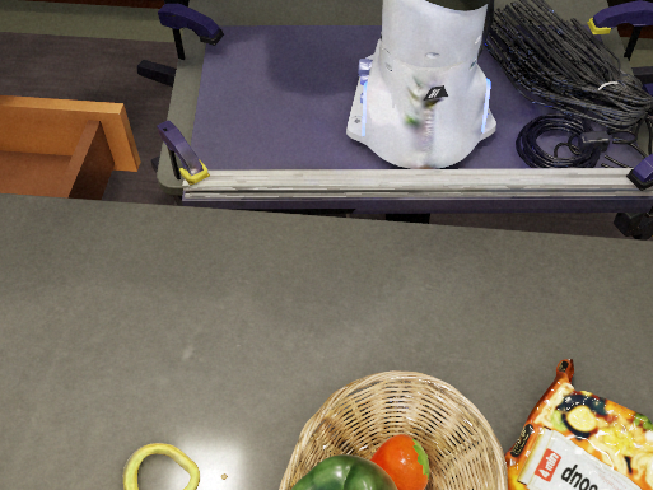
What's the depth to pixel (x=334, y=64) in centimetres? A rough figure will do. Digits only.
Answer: 105
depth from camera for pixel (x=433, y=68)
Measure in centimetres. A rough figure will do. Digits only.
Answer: 80
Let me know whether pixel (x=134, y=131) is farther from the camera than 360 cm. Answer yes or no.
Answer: No
